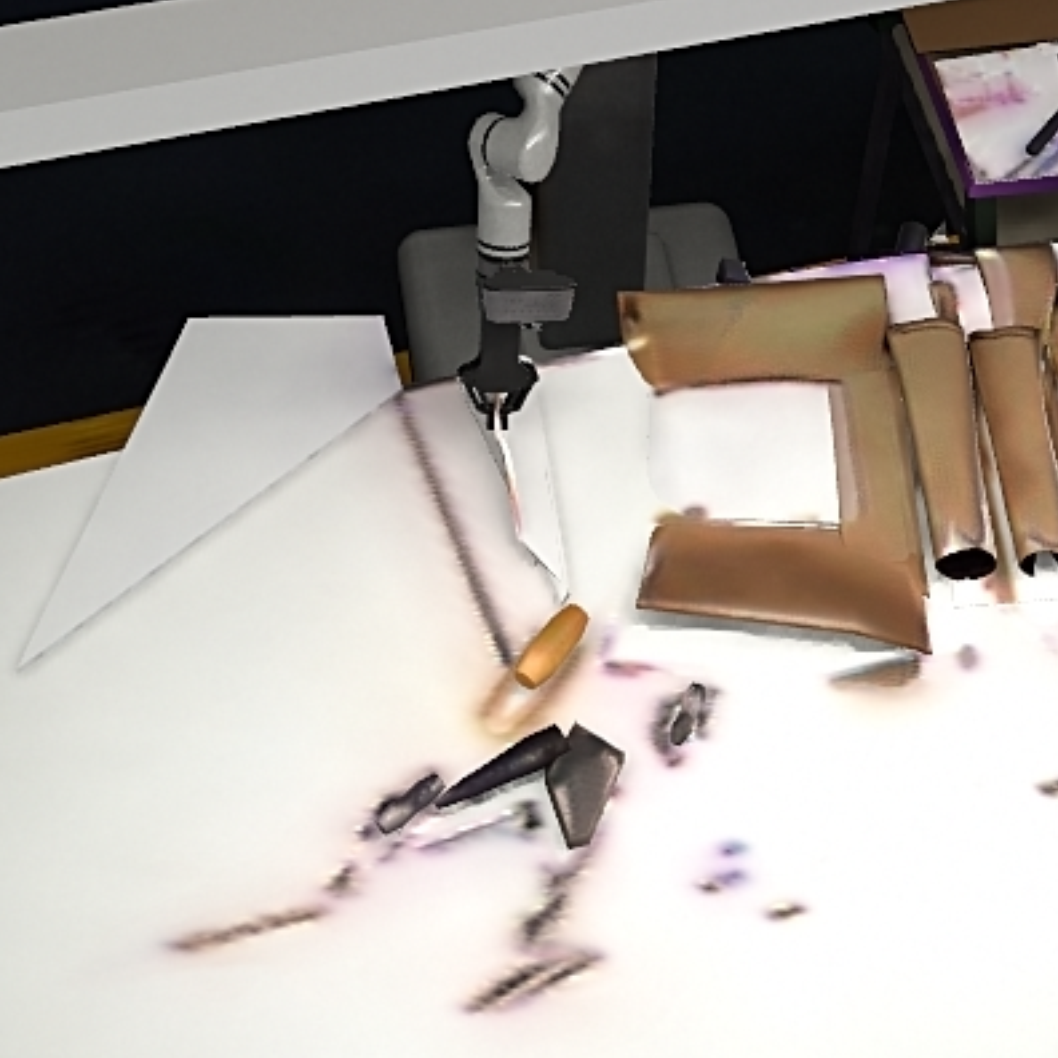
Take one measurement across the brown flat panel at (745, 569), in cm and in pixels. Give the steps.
Actual size ≈ 32.3 cm
Edges: (647, 554), (924, 598)
Size in the image = √((924 − 647)² + (598 − 554)²) = 280 px
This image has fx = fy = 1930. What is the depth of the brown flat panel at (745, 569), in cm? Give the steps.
Distance from the camera = focal length × actual size / size in the image = 1930 × 32.3 / 280 = 222.6 cm
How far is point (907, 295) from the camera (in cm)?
243.6
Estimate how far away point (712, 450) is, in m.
2.325
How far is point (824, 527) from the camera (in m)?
2.282
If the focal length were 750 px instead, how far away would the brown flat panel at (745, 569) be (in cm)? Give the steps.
Distance from the camera = focal length × actual size / size in the image = 750 × 32.3 / 280 = 86.5 cm
